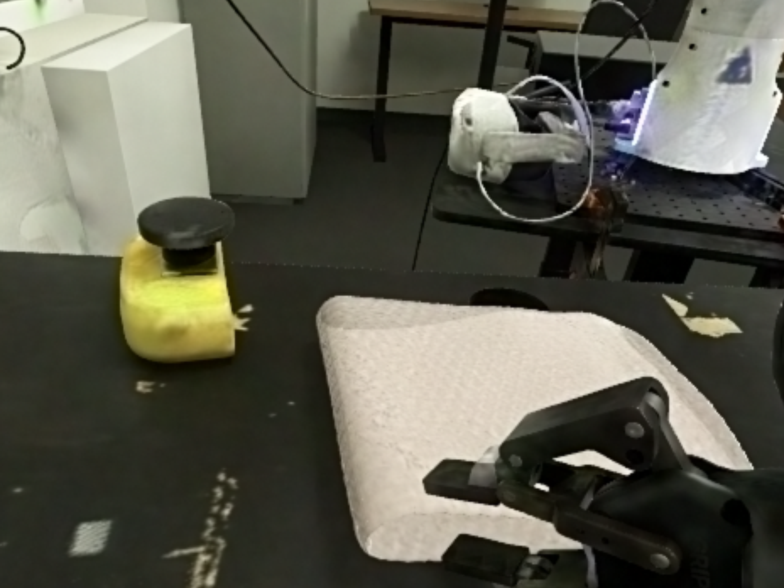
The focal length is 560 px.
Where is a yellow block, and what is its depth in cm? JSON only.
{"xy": [188, 228], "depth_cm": 39.7}
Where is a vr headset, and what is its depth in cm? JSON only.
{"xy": [512, 134], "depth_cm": 66.8}
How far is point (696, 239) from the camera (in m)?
0.627
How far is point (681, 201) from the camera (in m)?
0.682
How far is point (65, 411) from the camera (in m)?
0.363
